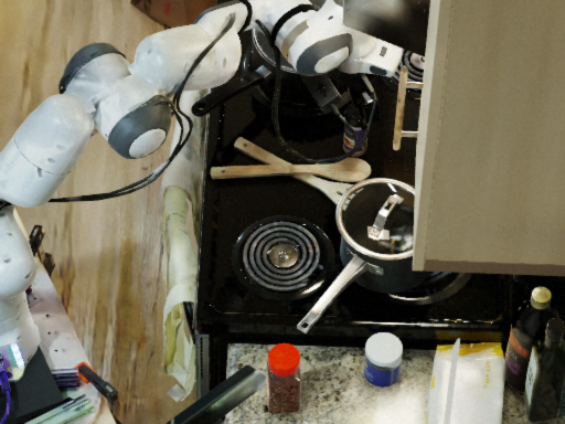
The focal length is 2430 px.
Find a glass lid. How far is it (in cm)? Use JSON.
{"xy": [365, 213], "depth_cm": 431.8}
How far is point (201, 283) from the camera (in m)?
4.38
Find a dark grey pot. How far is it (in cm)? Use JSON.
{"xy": [376, 271], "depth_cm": 430.2}
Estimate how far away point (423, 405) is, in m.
4.31
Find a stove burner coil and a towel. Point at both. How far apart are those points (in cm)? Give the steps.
Stove burner coil: at (283, 260), depth ~ 440.7 cm
Towel: at (180, 263), depth ~ 447.7 cm
Offset in the image plane ~ 19.1 cm
Depth offset = 447.7 - 440.7 = 7.0 cm
Total distance = sqrt(offset in the image plane**2 + depth offset**2) = sqrt(19.1**2 + 7.0**2) = 20.3 cm
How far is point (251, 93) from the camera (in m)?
4.65
